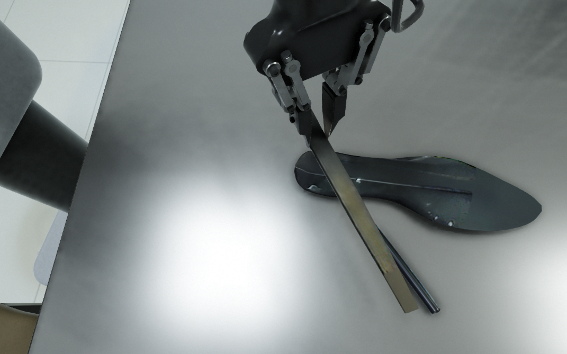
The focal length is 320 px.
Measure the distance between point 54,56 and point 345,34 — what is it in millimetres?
1742

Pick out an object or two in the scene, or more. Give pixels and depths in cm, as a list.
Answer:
- dark insole (498, 200): 37.1 cm
- long flat strip (327, 159): 29.6 cm

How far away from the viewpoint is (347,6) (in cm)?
17.8

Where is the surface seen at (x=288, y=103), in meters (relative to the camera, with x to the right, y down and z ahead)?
(0.004, -0.050, 0.223)

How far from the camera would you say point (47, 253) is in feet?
2.856

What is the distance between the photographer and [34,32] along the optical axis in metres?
1.525

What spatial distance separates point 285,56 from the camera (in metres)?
0.194

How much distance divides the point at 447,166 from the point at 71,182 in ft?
1.790

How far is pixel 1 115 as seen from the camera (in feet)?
1.158

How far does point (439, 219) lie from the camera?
356 millimetres

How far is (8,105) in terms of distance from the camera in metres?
0.359

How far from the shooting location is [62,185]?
0.492 meters

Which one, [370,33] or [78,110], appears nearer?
[370,33]

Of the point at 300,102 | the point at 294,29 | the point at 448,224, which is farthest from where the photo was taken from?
the point at 448,224

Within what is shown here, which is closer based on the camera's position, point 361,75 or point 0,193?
point 361,75

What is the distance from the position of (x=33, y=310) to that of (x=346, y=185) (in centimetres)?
93.3

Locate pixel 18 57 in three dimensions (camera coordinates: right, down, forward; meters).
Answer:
(-0.306, -0.138, 0.362)

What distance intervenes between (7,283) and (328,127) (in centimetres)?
137.1
